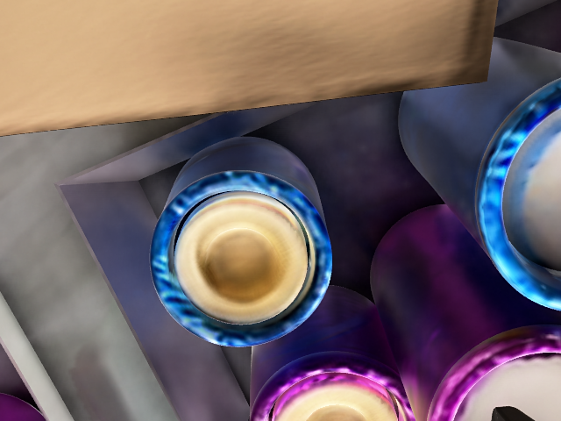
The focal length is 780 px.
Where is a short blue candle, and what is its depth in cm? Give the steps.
Location: (215, 279)
Edges: (149, 265), (325, 221)
Apparent size = √((325 - 149)² + (265 - 221)²) = 181 px
Real size ≈ 5.0 cm
Depth = focal length × real size / apparent size = 780 × 5.0 / 181 = 21.5 cm
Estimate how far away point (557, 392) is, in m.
0.179
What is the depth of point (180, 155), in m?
0.256
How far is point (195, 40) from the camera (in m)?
0.161
